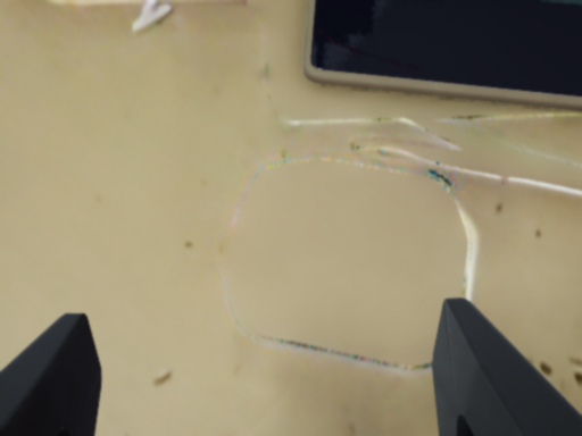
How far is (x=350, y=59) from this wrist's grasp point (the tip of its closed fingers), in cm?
22.6

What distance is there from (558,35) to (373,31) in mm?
83

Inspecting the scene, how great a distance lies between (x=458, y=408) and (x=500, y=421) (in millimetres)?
16

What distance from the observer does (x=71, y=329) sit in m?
0.088

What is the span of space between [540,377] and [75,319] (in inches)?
2.27

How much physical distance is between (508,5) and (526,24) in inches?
0.49

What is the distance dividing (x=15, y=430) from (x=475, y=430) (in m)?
0.049

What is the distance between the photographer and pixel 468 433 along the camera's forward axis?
0.281 ft

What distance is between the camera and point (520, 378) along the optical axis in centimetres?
7.2

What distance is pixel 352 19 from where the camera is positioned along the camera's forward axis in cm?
31.1

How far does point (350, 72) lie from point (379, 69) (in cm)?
1.3

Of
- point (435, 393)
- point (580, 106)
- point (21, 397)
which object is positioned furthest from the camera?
point (580, 106)

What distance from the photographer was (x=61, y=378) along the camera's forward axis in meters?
0.084

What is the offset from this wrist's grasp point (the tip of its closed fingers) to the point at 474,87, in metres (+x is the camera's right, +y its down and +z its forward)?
(0.084, -0.073, 0.202)

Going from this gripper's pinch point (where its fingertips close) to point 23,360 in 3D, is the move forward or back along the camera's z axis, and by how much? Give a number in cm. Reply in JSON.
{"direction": "back", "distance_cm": 1.7}

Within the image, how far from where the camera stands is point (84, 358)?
3.67 inches

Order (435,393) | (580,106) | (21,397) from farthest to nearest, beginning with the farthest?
(580,106) → (435,393) → (21,397)

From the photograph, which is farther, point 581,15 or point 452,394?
point 581,15

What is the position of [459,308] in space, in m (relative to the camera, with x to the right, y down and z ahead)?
(0.021, 0.011, 0.088)

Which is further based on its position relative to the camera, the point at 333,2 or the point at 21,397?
the point at 333,2

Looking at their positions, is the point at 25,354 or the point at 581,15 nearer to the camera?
the point at 25,354

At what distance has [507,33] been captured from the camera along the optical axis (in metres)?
0.309

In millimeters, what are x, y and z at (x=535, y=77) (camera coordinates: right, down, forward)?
(107, -61, 301)

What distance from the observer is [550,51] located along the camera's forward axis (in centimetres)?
30.6

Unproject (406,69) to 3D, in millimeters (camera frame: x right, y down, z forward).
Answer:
(51, -65, 302)

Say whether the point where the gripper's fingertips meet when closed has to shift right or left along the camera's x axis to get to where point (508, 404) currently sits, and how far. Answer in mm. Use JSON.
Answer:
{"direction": "right", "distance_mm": 25}

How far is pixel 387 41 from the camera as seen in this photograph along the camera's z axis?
0.307 m
